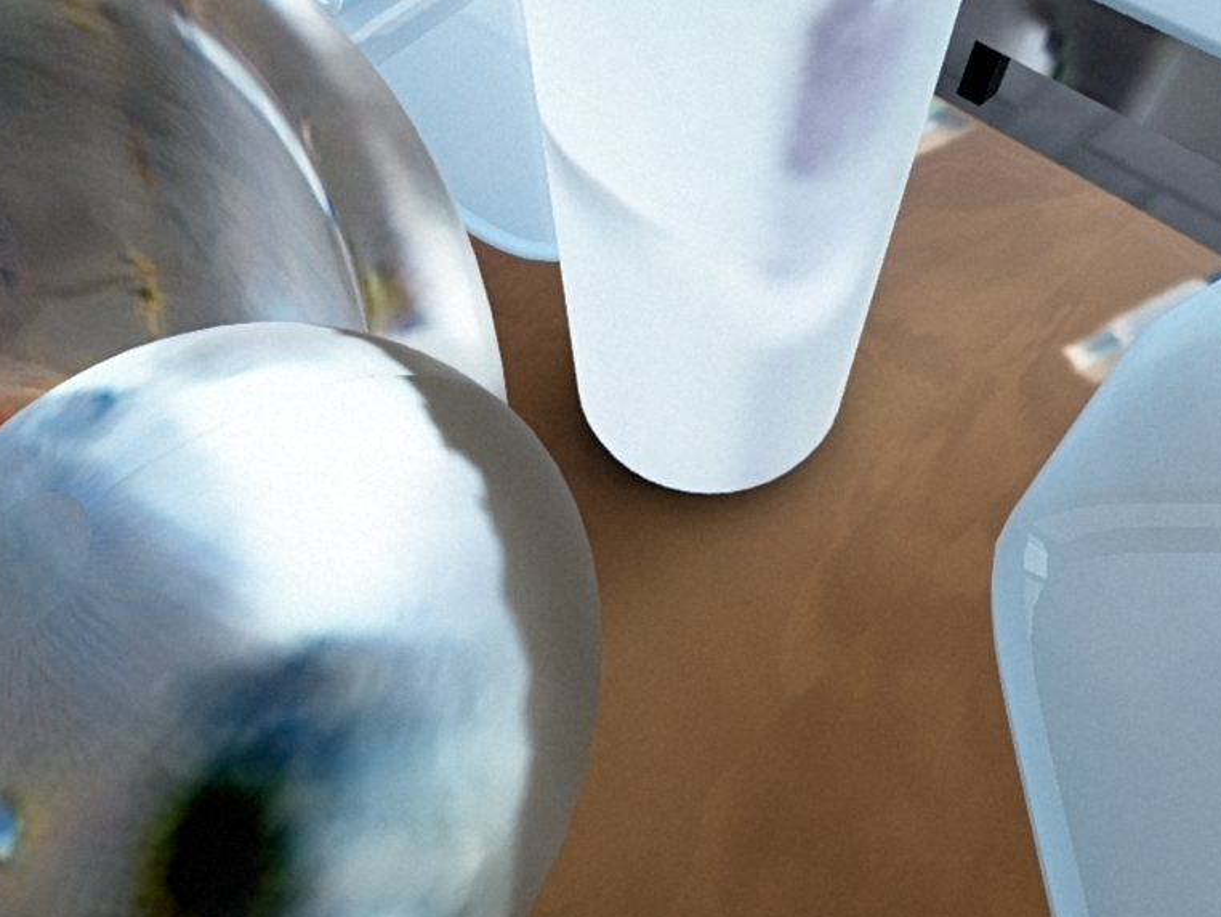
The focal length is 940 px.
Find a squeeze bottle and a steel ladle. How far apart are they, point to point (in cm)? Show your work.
Squeeze bottle: at (723, 250), depth ≈ 12.5 cm
Steel ladle: at (233, 882), depth ≈ 5.2 cm
Offset in the image plane ≈ 6.3 cm
Depth offset = 12.5 − 5.2 = 7.3 cm
Distance = √(offset in the image plane² + depth offset²) = √(6.3² + 7.3²) = 9.6 cm
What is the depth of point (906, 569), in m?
0.18
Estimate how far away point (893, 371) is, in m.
0.20
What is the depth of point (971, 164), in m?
0.23
